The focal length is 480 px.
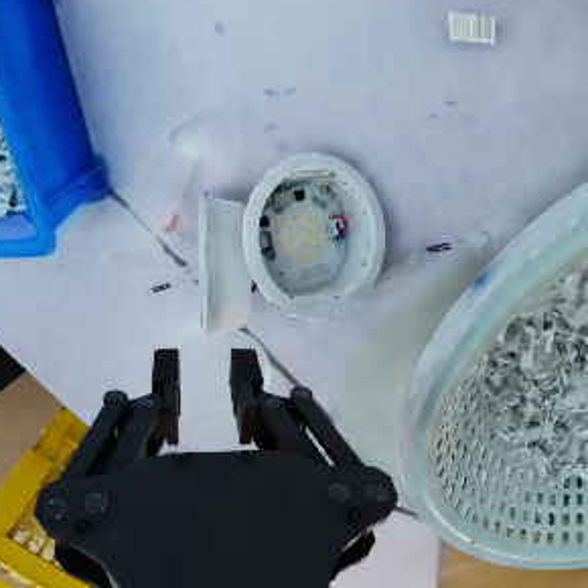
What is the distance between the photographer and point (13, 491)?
717 millimetres

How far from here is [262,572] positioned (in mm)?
93

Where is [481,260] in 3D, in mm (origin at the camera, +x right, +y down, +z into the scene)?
(98, -16, 240)

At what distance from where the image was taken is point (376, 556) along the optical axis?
42.8 centimetres

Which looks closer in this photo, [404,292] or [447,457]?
[447,457]

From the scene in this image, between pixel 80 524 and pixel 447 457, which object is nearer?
pixel 80 524

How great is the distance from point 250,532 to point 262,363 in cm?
20.3

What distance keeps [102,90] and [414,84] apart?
15.3cm

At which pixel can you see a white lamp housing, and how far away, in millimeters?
[278,238], 221 millimeters

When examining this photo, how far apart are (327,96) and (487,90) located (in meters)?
0.074

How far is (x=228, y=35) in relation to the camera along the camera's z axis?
7.67 inches

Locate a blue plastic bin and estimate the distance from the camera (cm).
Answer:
(5, 35), 16.0 cm

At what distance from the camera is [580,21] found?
0.165 meters

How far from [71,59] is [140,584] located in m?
0.234

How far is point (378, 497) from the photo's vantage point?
0.372 feet

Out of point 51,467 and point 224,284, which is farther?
point 51,467

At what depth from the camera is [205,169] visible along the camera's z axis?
0.770ft

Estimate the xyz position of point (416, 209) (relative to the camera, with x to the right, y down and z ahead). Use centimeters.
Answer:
(6.1, -4.0, 23.0)

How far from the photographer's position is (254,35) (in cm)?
19.4
